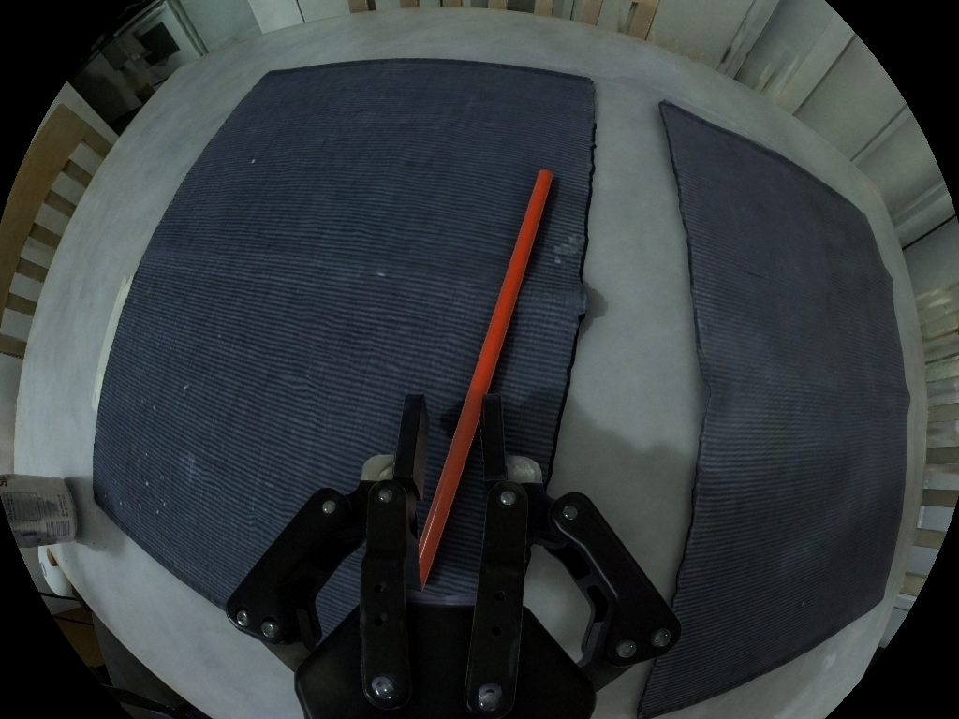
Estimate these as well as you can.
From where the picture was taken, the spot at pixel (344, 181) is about eighteen centimetres away.
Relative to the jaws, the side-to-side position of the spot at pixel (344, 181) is seven centimetres to the left.
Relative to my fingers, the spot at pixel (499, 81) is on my right.
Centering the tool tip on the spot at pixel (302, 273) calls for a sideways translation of nine centimetres to the left.
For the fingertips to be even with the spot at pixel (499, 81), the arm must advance twenty-one centimetres.
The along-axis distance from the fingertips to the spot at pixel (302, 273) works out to seven centimetres.
